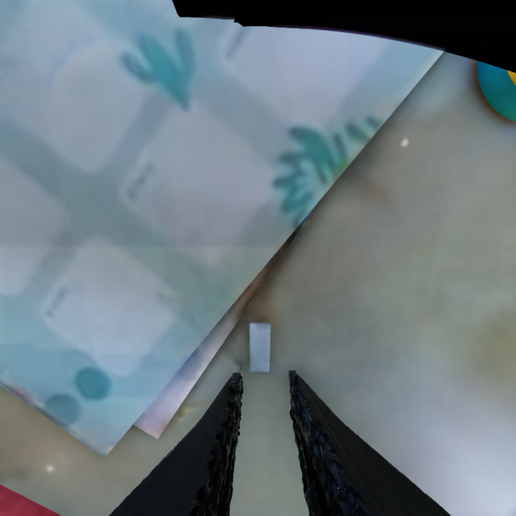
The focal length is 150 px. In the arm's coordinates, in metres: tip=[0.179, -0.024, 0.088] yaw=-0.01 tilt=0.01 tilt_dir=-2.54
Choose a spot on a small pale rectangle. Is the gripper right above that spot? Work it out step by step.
Small pale rectangle: at (262, 355)
Going straight down, the gripper lands at: (264, 364)
Offset right in the picture: about -0.001 m
Offset up in the picture: about 0.005 m
Picture right, in the arm's axes = (cos(yaw), sin(yaw)) = (cos(-0.01), sin(-0.01)) = (1.000, -0.010)
Picture up, in the arm's axes = (-sin(yaw), cos(yaw)) = (0.010, 1.000)
Move = offset right * picture right + offset up * picture up = -0.001 * (1.000, -0.010) + 0.005 * (0.010, 1.000) = (-0.001, 0.005) m
Target = tip + move = (0.179, -0.024) + (-0.001, 0.005) = (0.178, -0.019) m
Distance to move = sqrt((-0.001)^2 + 0.005^2) = 0.005 m
Lined up (within 0.02 m)? 0.005 < 0.02, so yes
